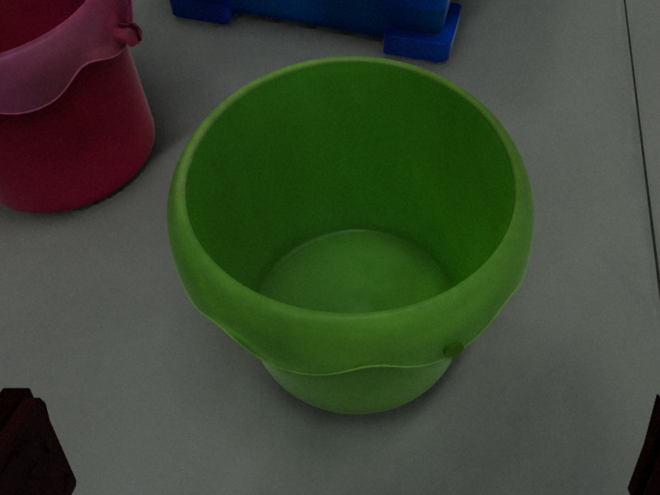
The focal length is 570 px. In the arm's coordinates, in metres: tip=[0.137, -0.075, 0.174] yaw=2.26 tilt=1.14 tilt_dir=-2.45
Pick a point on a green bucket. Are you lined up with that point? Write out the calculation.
Green bucket: at (358, 266)
Where the gripper would land, going straight down: below the image
Offset right in the image ≈ -0.004 m
Offset up in the image ≈ 0.120 m
Image right, in the arm's axes = (cos(yaw), sin(yaw)) = (cos(2.26), sin(2.26)) = (-0.636, 0.772)
Image up, in the arm's axes = (-sin(yaw), cos(yaw)) = (-0.772, -0.636)
Move = offset right * image right + offset up * image up = -0.004 * (-0.636, 0.772) + 0.120 * (-0.772, -0.636) = (-0.090, -0.079) m
Target = tip + move = (0.137, -0.075) + (-0.090, -0.079) = (0.047, -0.154) m
Distance to move = sqrt((-0.090)^2 + (-0.079)^2) = 0.120 m
Lined up (within 0.02 m)? 0.120 >= 0.02, so no
